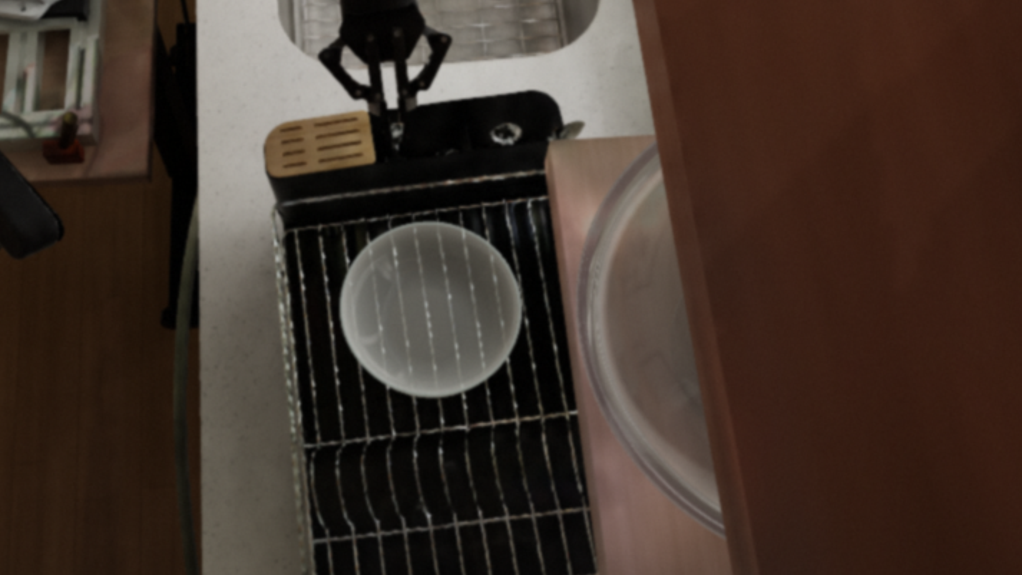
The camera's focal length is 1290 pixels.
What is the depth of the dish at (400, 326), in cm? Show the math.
Actual span ≈ 17.7 cm
Edges: (367, 246), (493, 372)
Span in pixels = √((493 − 367)² + (372 − 246)²) = 178 px
Distance from the camera = focal length × actual span ÷ span in pixels = 1290 × 17.7 ÷ 178 = 128.3 cm
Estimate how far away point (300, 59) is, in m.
1.56
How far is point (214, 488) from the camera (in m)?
1.34
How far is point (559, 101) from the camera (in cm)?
151.9
